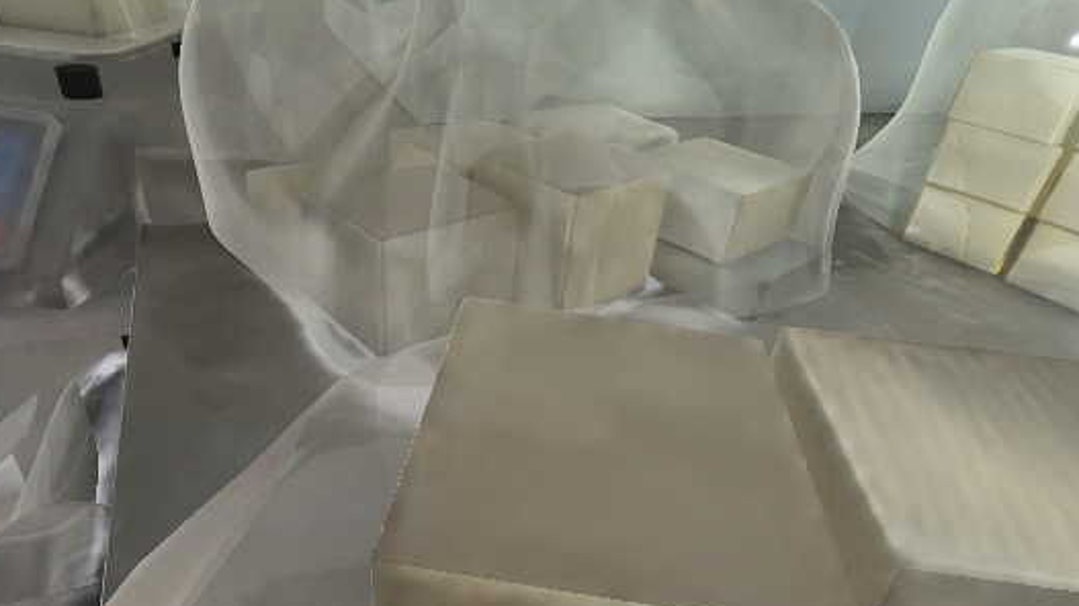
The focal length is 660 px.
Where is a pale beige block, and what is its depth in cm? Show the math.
Location: (590, 207)
Edge pixels: (582, 288), (587, 186)
Apparent span = sqrt((587 - 582)^2 + (288 - 186)^2) = 102 px
Real span ≈ 5.3 cm
Depth = focal length * real span / apparent span = 660 * 5.3 / 102 = 34.3 cm
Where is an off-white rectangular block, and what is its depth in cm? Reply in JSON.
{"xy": [942, 228], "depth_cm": 45.8}
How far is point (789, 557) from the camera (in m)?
0.103
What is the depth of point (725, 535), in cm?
10.5
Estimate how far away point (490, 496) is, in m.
0.108
